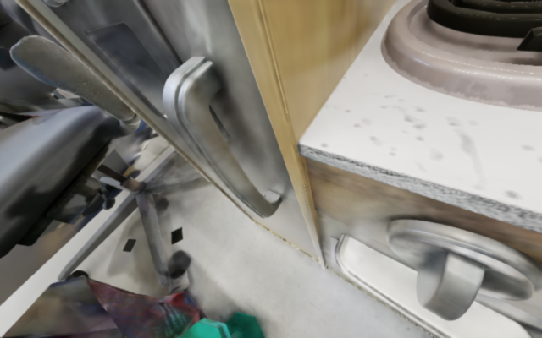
The surface at x=341, y=43 lies at roughly 0.092 meters from the camera.
Looking through the camera, the surface at x=174, y=121 is about 0.086 meters away.
Looking at the surface at x=1, y=307 and the oven knob at pixel x=449, y=289, the camera sits closer to the oven knob at pixel x=449, y=289.
Of the pair the surface at x=48, y=151 and the surface at x=241, y=218, the one farther out is the surface at x=241, y=218.
For the surface at x=142, y=244 versus the surface at x=406, y=135, closer to the camera is the surface at x=406, y=135.
